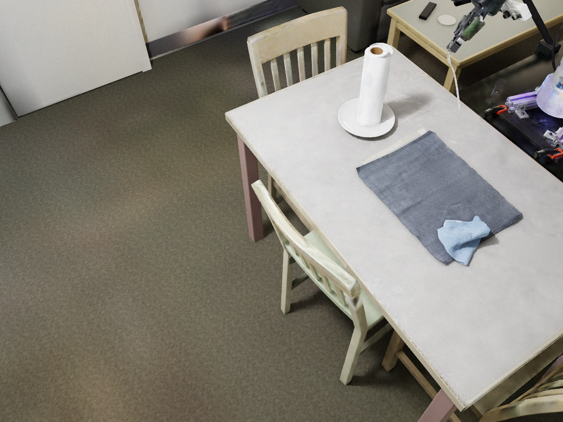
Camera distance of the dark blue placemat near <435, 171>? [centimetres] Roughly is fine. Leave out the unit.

163

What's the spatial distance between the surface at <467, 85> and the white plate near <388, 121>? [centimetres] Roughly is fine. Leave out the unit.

156

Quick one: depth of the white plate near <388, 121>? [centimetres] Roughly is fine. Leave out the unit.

176

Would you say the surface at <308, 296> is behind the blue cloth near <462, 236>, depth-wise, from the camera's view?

yep

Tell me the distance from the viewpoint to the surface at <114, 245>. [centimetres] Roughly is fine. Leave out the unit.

240

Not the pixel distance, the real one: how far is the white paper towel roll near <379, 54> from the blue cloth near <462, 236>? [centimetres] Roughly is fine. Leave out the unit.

62

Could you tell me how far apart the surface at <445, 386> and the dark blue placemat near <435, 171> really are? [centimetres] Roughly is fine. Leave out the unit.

69

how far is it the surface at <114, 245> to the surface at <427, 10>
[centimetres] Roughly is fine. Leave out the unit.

202

